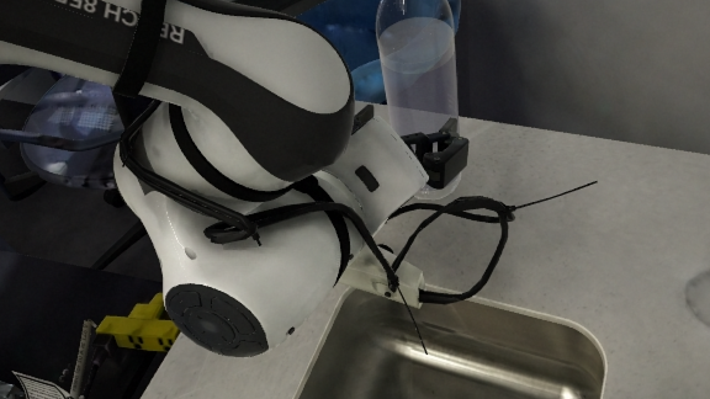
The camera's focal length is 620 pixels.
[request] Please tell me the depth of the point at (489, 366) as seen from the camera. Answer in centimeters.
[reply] approximately 72.6 cm
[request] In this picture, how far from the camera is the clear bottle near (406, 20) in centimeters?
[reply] approximately 54.2 cm
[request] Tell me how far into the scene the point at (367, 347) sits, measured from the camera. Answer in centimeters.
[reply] approximately 76.4 cm
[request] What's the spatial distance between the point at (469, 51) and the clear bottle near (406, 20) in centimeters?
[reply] approximately 98.3 cm
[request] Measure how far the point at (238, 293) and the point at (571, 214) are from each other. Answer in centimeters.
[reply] approximately 43.7 cm
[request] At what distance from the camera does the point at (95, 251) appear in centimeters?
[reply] approximately 192.9 cm
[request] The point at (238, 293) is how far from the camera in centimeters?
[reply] approximately 36.5 cm
